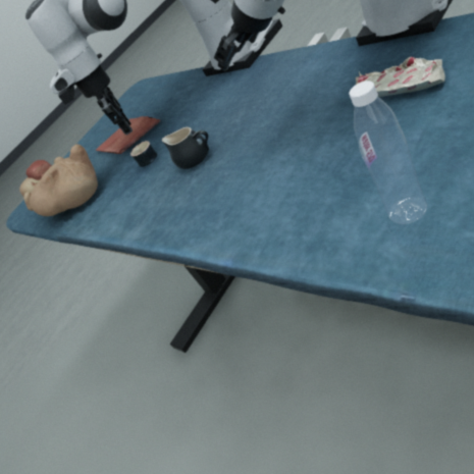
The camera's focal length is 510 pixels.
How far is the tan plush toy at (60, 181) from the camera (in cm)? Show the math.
Real size ≈ 20.3 cm
Endpoints: (23, 197), (93, 168)
Apparent size = √((93 - 23)² + (197 - 168)²) = 76 px
Depth = focal length · real size / apparent size = 510 · 20.3 / 76 = 136.2 cm
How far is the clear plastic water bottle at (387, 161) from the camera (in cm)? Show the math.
Real size ≈ 5.5 cm
Endpoints: (369, 170), (409, 152)
Apparent size = √((409 - 369)² + (170 - 152)²) = 44 px
Depth = focal length · real size / apparent size = 510 · 5.5 / 44 = 63.8 cm
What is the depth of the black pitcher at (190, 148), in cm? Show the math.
Real size ≈ 9.8 cm
Endpoints: (180, 128), (198, 165)
Apparent size = √((198 - 180)² + (165 - 128)²) = 41 px
Depth = focal length · real size / apparent size = 510 · 9.8 / 41 = 121.9 cm
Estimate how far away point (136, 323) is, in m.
2.101
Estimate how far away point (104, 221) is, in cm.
120.9
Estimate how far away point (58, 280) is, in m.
2.670
